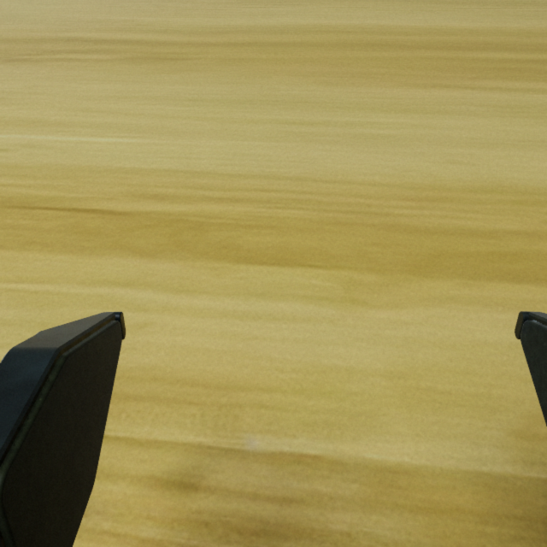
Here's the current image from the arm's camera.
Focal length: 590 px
- viewer distance to the surface at [61, 167] (centimetres): 30.0
- viewer distance to the surface at [250, 238] (centimetres): 25.4
- viewer distance to the surface at [205, 212] (centimetres): 26.8
- viewer distance to the surface at [232, 251] (centimetres): 24.9
- viewer distance to the surface at [99, 297] (centimetres): 23.4
- viewer distance to the surface at [514, 49] (centimetres): 36.7
- the surface at [205, 212] distance from the surface at [61, 167] (centimetres): 8.6
- line length the surface at [232, 251] to the surface at [489, 16] (centimetres): 27.9
